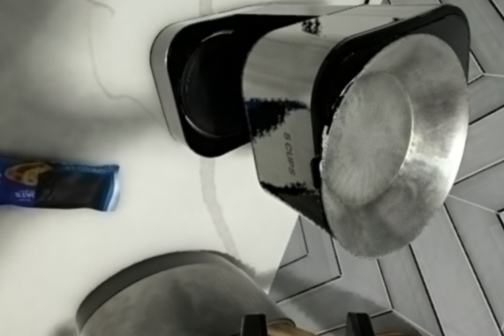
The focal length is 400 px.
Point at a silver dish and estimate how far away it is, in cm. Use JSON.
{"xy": [417, 87], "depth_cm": 26.5}
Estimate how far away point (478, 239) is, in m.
0.433
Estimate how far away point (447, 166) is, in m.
0.280
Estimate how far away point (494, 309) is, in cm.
40.5
